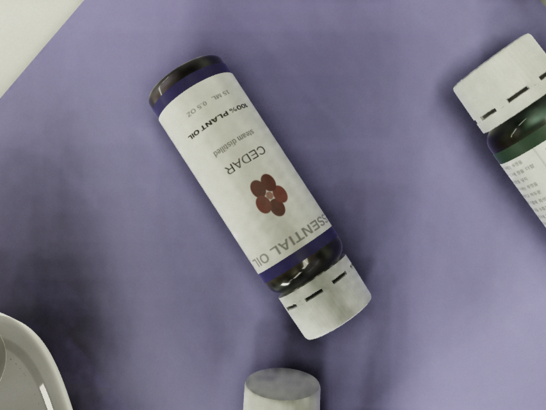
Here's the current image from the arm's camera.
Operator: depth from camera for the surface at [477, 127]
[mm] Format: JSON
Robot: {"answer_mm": 150}
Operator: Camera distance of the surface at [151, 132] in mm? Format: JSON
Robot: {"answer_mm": 175}
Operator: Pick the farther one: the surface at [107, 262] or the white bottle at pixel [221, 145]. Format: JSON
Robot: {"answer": "surface at [107, 262]"}
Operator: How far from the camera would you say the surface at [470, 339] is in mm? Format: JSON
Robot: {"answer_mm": 157}
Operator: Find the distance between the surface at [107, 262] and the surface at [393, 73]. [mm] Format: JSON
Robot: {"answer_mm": 105}
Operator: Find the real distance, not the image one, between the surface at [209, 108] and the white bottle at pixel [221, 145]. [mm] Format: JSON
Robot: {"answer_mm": 10}
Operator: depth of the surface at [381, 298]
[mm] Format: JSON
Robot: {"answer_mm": 162}
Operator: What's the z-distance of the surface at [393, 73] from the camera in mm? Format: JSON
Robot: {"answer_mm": 154}
